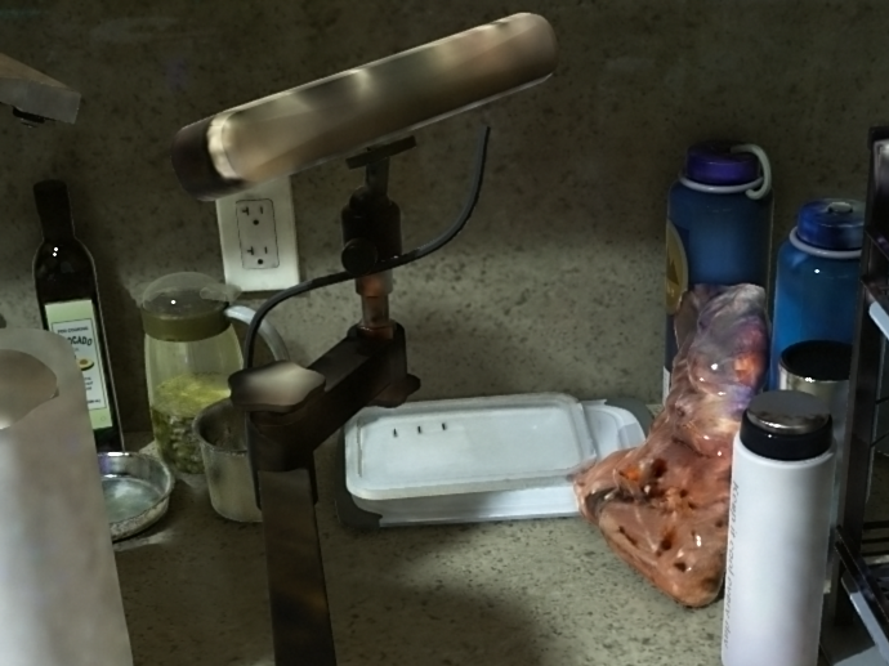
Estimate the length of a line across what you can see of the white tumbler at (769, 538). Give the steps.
Physical span: about 7.2 cm
Edge pixels: (728, 536), (828, 542)
Span in the image = sqrt((828 - 728)^2 + (542 - 536)^2) = 100 px
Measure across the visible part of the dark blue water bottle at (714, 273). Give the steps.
Physical span: about 9.3 cm
Edge pixels: (666, 271), (769, 277)
Span in the image = sqrt((769 - 666)^2 + (277 - 271)^2) = 103 px
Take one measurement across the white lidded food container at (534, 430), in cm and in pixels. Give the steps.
Physical span: about 23.0 cm
Edge pixels: (345, 454), (589, 435)
Span in the image = sqrt((589 - 345)^2 + (454 - 435)^2) = 245 px
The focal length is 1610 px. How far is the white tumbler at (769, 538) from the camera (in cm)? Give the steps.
Distance from the camera = focal length * physical span / span in the image = 1610 * 7.2 / 100 = 115.9 cm
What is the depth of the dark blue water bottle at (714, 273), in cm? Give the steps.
Distance from the camera = focal length * physical span / span in the image = 1610 * 9.3 / 103 = 145.4 cm
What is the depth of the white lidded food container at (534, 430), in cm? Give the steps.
Distance from the camera = focal length * physical span / span in the image = 1610 * 23.0 / 245 = 151.1 cm
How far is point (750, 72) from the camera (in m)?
1.439
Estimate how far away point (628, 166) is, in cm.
147.7
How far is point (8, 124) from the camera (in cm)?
142.5
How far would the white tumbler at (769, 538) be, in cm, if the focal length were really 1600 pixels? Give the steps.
Distance from the camera = focal length * physical span / span in the image = 1600 * 7.2 / 100 = 115.2 cm
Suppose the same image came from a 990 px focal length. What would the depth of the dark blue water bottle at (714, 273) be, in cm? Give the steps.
Distance from the camera = focal length * physical span / span in the image = 990 * 9.3 / 103 = 89.4 cm
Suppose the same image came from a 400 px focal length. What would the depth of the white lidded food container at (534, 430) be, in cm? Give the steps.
Distance from the camera = focal length * physical span / span in the image = 400 * 23.0 / 245 = 37.6 cm
